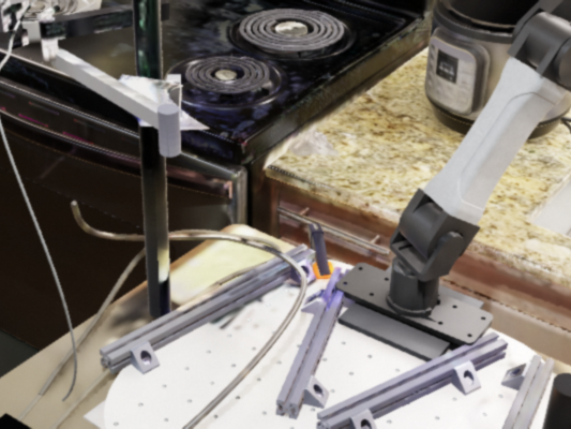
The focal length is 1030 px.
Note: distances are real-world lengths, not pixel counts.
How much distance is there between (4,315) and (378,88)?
92.0 cm

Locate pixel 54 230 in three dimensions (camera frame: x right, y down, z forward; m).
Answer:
(-0.426, 0.029, 1.882)

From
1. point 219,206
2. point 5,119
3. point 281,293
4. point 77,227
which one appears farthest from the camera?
point 77,227

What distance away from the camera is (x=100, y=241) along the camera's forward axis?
1817 mm

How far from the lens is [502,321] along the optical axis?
59.10 inches

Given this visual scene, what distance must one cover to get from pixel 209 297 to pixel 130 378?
0.519 ft

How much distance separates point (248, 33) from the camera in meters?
1.83

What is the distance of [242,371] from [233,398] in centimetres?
4.2

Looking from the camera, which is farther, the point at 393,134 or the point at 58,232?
the point at 58,232

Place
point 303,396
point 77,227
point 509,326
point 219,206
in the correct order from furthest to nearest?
1. point 77,227
2. point 219,206
3. point 509,326
4. point 303,396

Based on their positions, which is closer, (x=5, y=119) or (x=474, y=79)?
(x=474, y=79)

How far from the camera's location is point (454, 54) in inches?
61.98

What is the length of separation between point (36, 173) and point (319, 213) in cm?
55.1

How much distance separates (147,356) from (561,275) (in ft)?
1.82

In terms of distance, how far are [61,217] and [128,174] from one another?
228 millimetres

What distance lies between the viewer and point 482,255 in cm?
142.9

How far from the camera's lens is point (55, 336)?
6.723 ft

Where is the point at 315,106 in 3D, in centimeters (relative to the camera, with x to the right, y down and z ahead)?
(4.9, -17.5, 166.8)

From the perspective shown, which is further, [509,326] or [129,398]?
[509,326]

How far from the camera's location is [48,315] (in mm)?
2028

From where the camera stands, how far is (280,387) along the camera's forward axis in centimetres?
123.1

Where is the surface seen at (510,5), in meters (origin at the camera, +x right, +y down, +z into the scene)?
(0.376, -0.348, 1.725)

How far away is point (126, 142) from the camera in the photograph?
5.426 feet
